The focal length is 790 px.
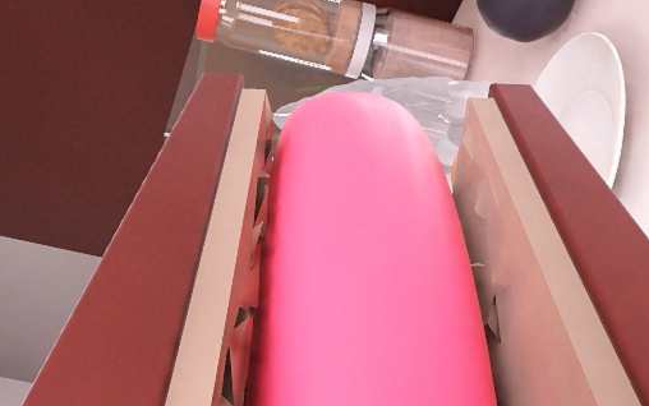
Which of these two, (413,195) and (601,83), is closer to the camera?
(413,195)

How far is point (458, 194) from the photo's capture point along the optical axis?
6.7cm

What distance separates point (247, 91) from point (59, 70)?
4.271 ft

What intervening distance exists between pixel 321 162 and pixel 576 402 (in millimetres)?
27

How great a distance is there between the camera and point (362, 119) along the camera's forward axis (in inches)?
2.57

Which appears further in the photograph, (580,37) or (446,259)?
(580,37)

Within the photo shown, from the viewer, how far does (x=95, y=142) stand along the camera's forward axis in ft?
4.713

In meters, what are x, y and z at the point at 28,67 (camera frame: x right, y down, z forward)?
(-0.484, -0.223, 1.278)

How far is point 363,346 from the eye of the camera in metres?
0.043

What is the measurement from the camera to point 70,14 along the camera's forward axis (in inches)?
45.85

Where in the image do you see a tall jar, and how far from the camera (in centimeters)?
(304,33), 90.9 centimeters

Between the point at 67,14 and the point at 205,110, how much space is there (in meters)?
1.200

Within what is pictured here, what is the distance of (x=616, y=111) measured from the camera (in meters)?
0.520

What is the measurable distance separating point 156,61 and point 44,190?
525 millimetres

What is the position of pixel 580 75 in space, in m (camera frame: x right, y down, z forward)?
(0.190, -0.095, 0.591)

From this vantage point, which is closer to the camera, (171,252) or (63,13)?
(171,252)

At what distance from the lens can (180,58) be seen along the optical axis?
1217mm

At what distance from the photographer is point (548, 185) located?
51mm
